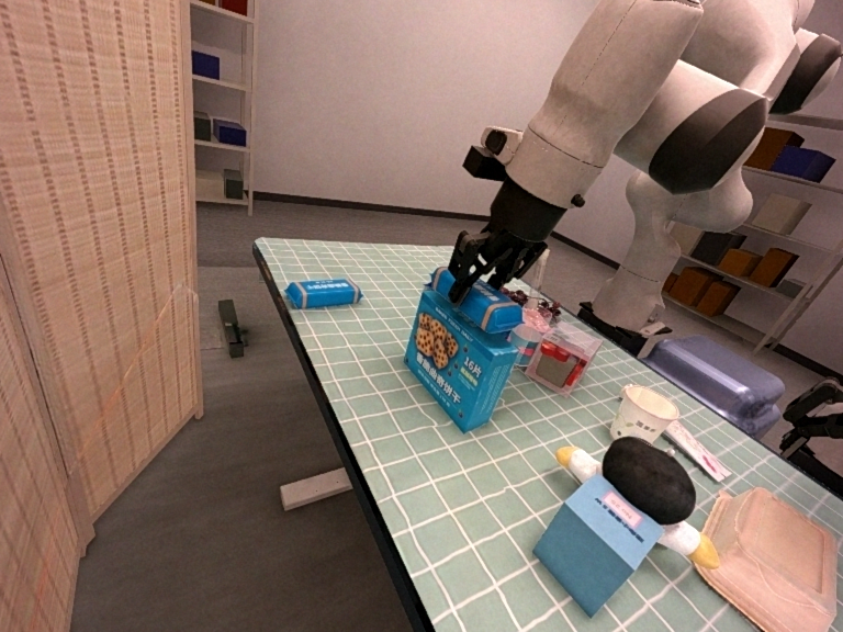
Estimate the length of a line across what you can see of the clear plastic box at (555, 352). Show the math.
Actual size ≈ 9.1 cm
Edge pixels: (538, 343), (586, 370)
Apparent size = √((586 - 538)² + (370 - 343)²) = 55 px
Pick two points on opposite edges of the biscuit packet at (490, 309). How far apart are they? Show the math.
Actual size ≈ 7.0 cm
Edge pixels: (468, 294), (514, 326)
Apparent size = √((514 - 468)² + (326 - 294)²) = 56 px
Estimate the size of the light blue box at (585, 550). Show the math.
Actual size ≈ 10.4 cm
Edge pixels: (558, 581), (630, 503)
Apparent size = √((630 - 558)² + (581 - 503)²) = 106 px
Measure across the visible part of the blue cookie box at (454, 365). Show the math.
Actual size ≈ 16.7 cm
Edge pixels: (410, 336), (500, 396)
Apparent size = √((500 - 410)² + (396 - 336)²) = 108 px
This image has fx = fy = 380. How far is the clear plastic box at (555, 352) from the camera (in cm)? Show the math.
Depth = focal length × actual size / apparent size = 380 × 9.1 / 55 = 62.9 cm
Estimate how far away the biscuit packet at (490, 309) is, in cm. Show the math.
Depth = focal length × actual size / apparent size = 380 × 7.0 / 56 = 47.5 cm
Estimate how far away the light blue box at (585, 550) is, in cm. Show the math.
Depth = focal length × actual size / apparent size = 380 × 10.4 / 106 = 37.3 cm
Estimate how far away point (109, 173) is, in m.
0.750
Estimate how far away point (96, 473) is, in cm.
92.5
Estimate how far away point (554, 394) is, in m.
0.663
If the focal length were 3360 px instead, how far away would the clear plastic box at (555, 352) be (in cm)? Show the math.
Depth = focal length × actual size / apparent size = 3360 × 9.1 / 55 = 555.9 cm
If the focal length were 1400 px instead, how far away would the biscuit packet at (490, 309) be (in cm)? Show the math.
Depth = focal length × actual size / apparent size = 1400 × 7.0 / 56 = 175.0 cm
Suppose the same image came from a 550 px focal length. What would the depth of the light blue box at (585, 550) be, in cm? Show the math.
Depth = focal length × actual size / apparent size = 550 × 10.4 / 106 = 54.0 cm
